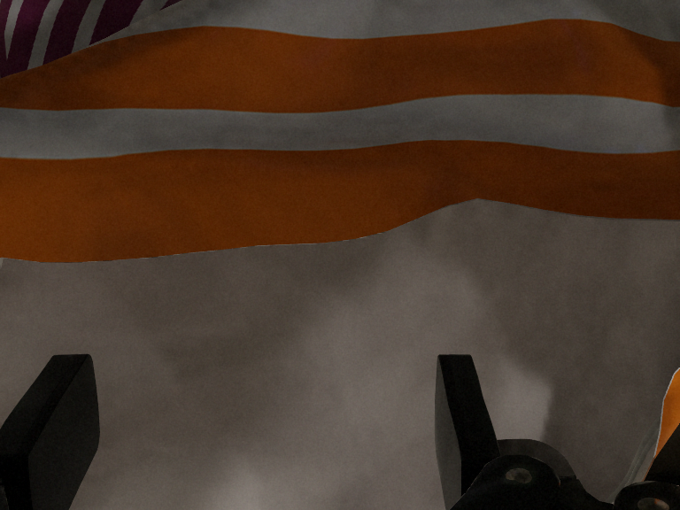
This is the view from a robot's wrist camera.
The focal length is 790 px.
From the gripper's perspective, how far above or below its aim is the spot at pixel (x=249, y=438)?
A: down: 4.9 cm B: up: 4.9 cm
A

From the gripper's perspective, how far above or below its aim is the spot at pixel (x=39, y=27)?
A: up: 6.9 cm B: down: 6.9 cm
A

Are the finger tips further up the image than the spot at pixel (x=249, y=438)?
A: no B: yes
B

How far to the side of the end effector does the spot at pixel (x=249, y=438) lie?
Left: 1.1 cm.

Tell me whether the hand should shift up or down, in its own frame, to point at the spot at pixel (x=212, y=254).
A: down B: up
A

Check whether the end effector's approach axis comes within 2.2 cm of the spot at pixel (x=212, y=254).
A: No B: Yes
A

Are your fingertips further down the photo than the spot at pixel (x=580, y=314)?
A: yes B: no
A

